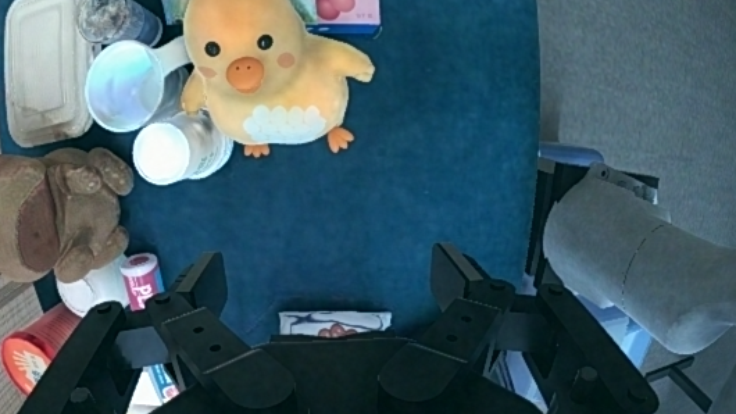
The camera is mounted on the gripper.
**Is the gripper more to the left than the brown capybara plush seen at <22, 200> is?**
nope

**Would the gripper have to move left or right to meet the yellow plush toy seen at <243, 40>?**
left

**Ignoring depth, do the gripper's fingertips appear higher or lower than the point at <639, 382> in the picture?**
higher

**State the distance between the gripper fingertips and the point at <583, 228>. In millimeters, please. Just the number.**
352

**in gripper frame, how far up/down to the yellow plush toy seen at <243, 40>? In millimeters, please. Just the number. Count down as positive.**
-114

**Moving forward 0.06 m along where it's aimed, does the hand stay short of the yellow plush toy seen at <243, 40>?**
yep

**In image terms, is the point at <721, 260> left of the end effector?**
nope

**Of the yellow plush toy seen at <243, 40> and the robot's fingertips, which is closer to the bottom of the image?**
the robot's fingertips

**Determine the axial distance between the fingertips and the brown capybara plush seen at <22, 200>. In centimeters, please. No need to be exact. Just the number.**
7

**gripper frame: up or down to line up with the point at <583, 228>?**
down

